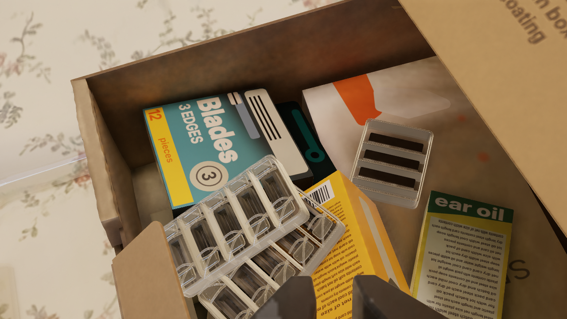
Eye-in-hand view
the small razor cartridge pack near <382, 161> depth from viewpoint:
35.7 centimeters.
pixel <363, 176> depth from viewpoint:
35.3 centimeters.
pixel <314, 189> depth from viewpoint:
31.9 centimeters.
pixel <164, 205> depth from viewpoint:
40.0 centimeters.
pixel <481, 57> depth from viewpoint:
18.3 centimeters.
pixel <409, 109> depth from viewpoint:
38.4 centimeters.
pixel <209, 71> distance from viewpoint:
35.5 centimeters.
